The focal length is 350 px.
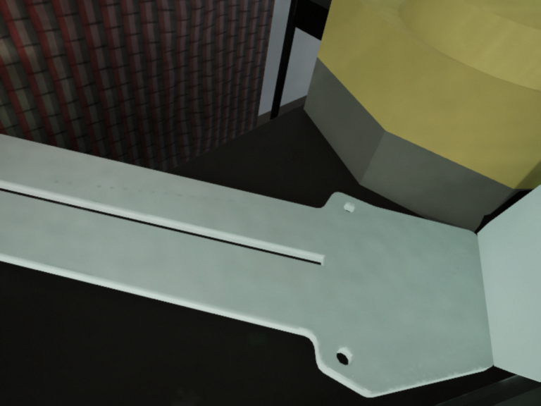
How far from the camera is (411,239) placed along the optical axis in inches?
4.47

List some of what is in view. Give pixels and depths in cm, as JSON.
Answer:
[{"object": "white bracket", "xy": [394, 309], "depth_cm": 9.5}]

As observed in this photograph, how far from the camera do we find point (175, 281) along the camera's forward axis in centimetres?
9.0

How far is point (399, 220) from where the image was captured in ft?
0.388

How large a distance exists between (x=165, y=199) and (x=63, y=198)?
0.029 metres

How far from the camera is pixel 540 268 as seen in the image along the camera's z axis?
8.4cm

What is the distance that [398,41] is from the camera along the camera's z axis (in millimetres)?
105

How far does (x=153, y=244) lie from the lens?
9.7 centimetres

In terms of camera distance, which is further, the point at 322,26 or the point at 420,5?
the point at 322,26

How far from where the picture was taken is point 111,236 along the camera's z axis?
0.097 meters

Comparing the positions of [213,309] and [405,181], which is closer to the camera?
[213,309]

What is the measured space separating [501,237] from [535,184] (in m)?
0.019

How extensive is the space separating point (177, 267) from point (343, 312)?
0.148 ft

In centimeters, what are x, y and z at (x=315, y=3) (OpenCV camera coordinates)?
(4.4, -19.9, 35.1)

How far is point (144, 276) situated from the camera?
0.295ft

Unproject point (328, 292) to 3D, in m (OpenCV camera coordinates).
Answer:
(0.016, 0.024, 0.096)

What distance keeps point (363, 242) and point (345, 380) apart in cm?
4.2

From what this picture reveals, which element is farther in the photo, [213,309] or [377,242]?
[377,242]
